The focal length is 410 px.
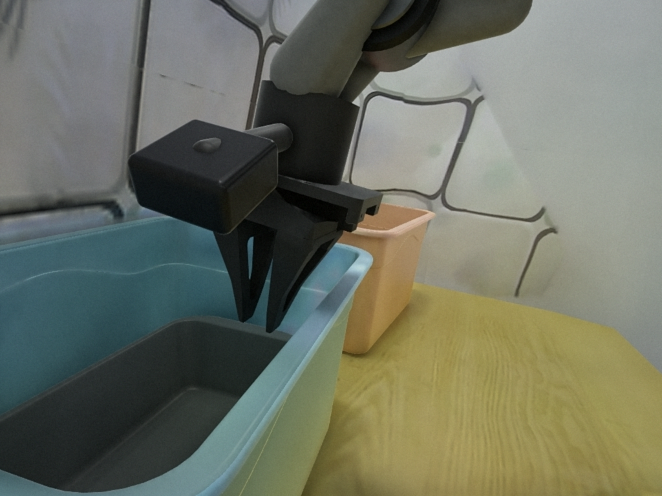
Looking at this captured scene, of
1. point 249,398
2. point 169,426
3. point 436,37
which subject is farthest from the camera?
point 169,426

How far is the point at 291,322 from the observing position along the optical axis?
1.291ft

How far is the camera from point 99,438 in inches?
11.25

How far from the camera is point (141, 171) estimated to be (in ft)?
0.477

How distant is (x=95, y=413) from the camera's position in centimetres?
28.5

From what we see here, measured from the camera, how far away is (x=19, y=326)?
26.4 centimetres

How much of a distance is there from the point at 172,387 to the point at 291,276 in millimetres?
204

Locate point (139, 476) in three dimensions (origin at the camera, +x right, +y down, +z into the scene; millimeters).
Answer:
(-126, 151, 271)

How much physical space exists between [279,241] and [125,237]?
0.645ft

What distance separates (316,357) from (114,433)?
167 mm

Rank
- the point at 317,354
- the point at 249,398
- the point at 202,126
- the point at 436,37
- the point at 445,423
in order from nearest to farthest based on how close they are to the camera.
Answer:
1. the point at 249,398
2. the point at 202,126
3. the point at 436,37
4. the point at 317,354
5. the point at 445,423

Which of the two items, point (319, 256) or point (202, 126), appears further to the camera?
point (319, 256)

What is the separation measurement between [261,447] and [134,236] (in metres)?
0.255

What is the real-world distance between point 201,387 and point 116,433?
8.4 centimetres

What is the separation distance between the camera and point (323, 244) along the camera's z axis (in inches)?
10.20

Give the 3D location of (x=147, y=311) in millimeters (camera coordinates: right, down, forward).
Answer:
(-174, 60, 389)

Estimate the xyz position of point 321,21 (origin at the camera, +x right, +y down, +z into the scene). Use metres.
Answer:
(-0.004, -0.103, 0.188)

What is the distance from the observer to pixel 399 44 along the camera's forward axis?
0.636ft

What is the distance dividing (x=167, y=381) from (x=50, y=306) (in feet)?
0.374

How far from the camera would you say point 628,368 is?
601 mm

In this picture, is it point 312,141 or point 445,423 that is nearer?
point 312,141

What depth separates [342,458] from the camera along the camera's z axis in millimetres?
351

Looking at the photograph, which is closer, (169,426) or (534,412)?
(169,426)
